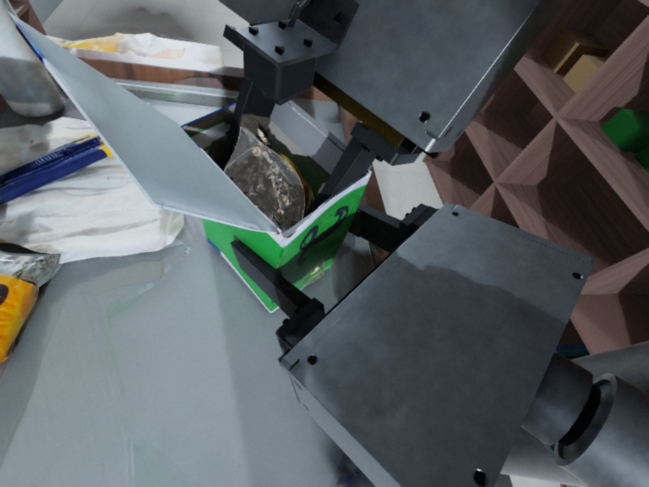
How much larger is the depth of the spot at pixel (27, 181) than that of the green box located at (137, 132)? 15.5cm
I need to know which is nearer the camera, the spot at pixel (369, 181) or the spot at pixel (203, 410). the spot at pixel (203, 410)
Could you estimate how far the spot at pixel (27, 407) is from the camera? 19.4cm
Is the spot at pixel (545, 395) further back in the scene than the spot at pixel (279, 296)? (yes/no) no
If I'm looking through this camera, how far away is the spot at pixel (364, 302)? 14.7cm
